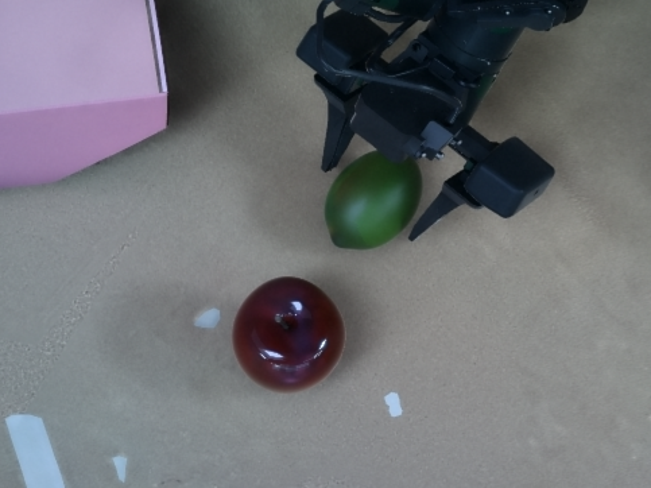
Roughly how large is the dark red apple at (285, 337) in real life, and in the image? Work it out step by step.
True span ≈ 7.5 cm
Edge pixels: (248, 376), (328, 295)
Span in the image = √((328 − 248)² + (376 − 295)²) = 114 px
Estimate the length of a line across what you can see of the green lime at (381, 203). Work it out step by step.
True span ≈ 6.2 cm
Edge pixels: (327, 194), (417, 209)
Span in the image = √((417 − 327)² + (209 − 194)²) = 91 px
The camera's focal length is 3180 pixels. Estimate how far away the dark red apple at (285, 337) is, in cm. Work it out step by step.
Depth = focal length × true span / span in the image = 3180 × 7.5 / 114 = 209.2 cm
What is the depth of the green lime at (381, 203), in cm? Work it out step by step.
Depth = focal length × true span / span in the image = 3180 × 6.2 / 91 = 216.7 cm
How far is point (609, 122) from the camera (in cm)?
224.9
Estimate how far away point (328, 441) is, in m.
2.14
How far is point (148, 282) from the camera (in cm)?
216.9
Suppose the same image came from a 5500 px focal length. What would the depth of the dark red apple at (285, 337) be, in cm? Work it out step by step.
Depth = focal length × true span / span in the image = 5500 × 7.5 / 114 = 361.8 cm
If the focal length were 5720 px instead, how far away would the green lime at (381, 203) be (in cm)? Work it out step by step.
Depth = focal length × true span / span in the image = 5720 × 6.2 / 91 = 389.7 cm
